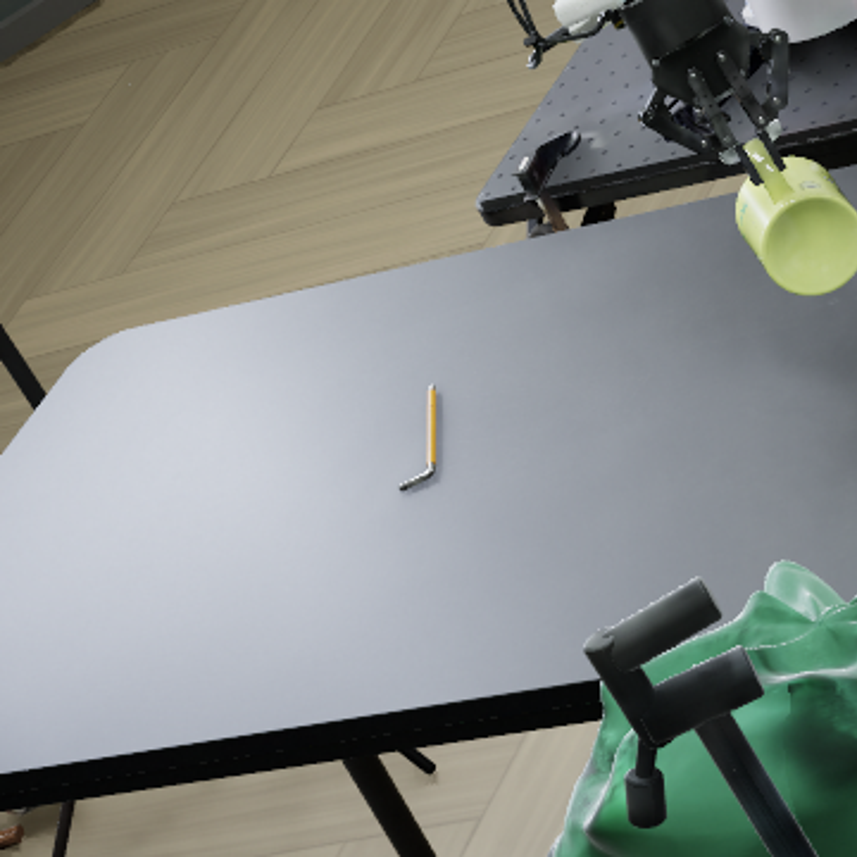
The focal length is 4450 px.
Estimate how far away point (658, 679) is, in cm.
294.3
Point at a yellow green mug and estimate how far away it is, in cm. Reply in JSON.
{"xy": [798, 244], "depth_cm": 346.3}
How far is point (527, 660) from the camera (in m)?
3.403
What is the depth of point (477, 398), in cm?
381.6
